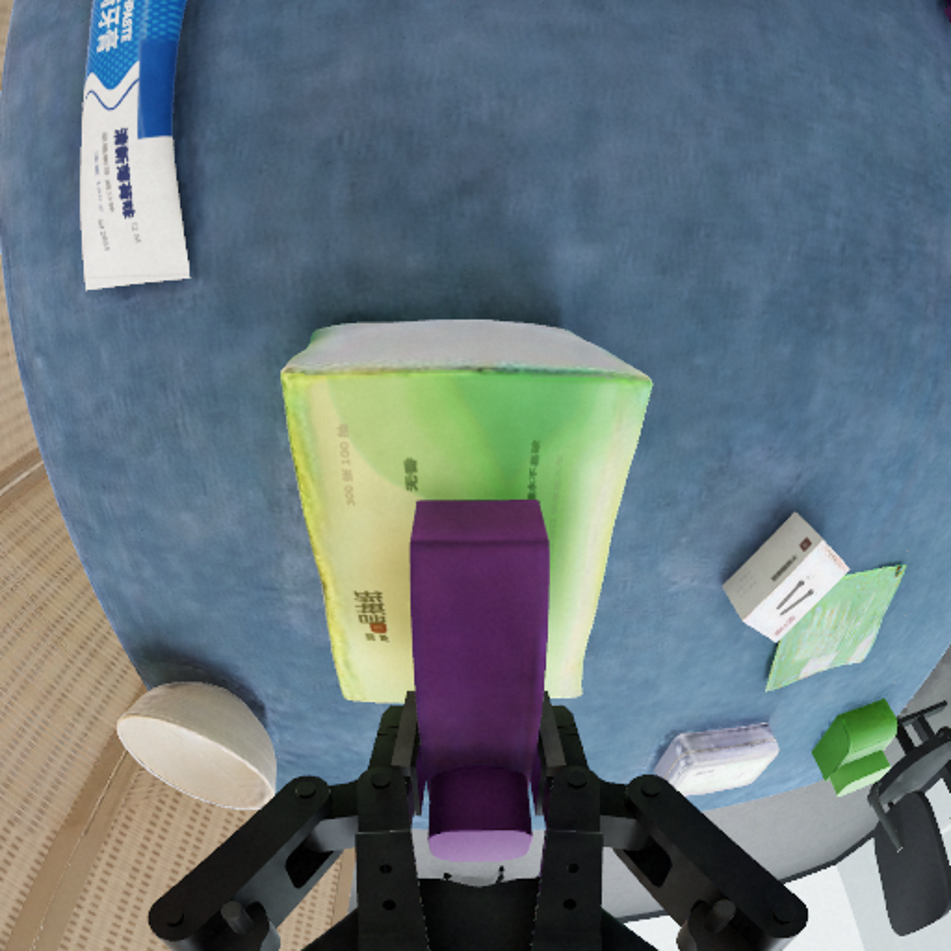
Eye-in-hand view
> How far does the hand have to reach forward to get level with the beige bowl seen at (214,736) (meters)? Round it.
Looks like 0.07 m.
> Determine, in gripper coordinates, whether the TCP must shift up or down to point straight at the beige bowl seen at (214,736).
Move the gripper down.
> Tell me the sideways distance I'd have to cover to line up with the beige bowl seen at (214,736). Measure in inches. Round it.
About 6 in to the left.
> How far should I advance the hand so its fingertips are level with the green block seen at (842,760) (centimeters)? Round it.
11 cm forward.
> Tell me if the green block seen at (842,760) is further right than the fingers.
Yes
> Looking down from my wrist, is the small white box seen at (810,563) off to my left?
No
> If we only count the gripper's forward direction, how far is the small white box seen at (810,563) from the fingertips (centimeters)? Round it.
About 6 cm, forward only.
